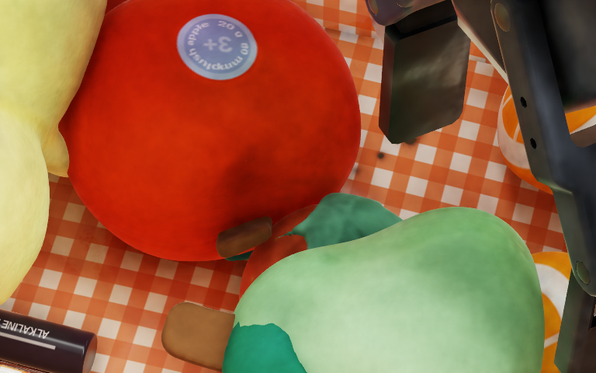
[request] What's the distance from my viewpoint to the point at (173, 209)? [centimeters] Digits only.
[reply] 48.0
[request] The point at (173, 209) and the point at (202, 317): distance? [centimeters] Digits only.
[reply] 3.9
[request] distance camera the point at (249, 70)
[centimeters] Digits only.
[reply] 47.7
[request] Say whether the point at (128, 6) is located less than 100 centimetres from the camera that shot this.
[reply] Yes.
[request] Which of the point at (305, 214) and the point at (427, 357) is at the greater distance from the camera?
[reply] point at (305, 214)
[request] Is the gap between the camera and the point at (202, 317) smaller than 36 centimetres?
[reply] No.
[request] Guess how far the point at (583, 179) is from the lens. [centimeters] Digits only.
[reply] 37.0
